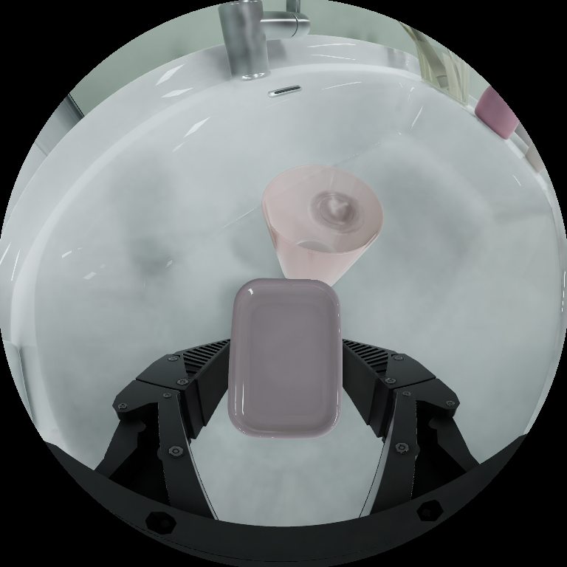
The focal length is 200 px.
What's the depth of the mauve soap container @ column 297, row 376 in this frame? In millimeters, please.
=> 101 millimetres
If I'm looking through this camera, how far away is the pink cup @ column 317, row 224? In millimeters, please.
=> 187 millimetres
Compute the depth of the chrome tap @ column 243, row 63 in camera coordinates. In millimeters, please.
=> 109 millimetres
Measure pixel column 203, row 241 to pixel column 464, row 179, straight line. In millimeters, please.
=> 433 millimetres
